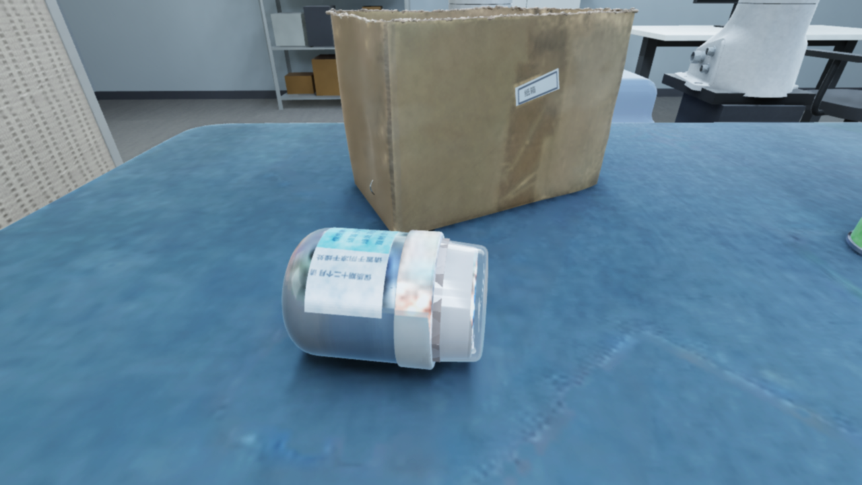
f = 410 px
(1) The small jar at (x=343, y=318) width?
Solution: 2.1 inches
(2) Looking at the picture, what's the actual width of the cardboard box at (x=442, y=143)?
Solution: 9.6 inches
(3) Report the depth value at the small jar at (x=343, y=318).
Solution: 7.1 inches
